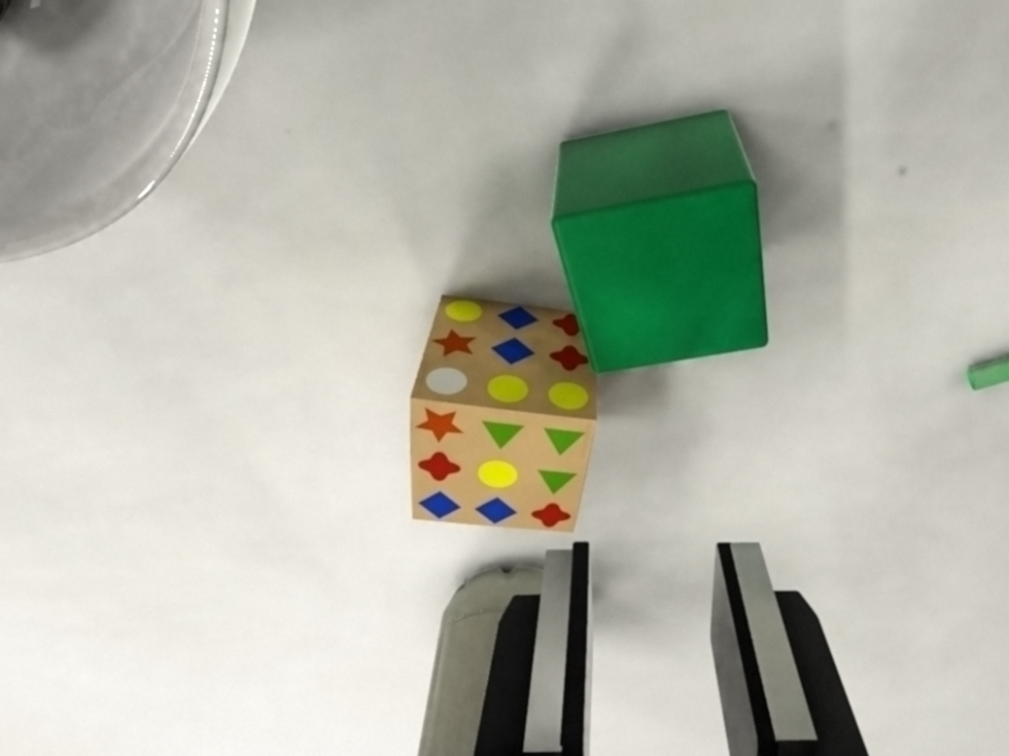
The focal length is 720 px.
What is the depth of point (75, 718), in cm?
43.3
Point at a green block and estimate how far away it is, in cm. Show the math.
Pixel: (700, 283)
Opposite edges: (638, 125), (685, 359)
Size in pixels = sqrt((685 - 638)^2 + (359 - 125)^2) = 239 px
Physical size: about 6.7 cm
Distance = focal length * physical size / size in pixels = 720 * 6.7 / 239 = 20.2 cm
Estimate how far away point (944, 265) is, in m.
0.240
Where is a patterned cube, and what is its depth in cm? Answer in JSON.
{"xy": [524, 386], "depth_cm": 21.5}
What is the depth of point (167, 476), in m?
0.300
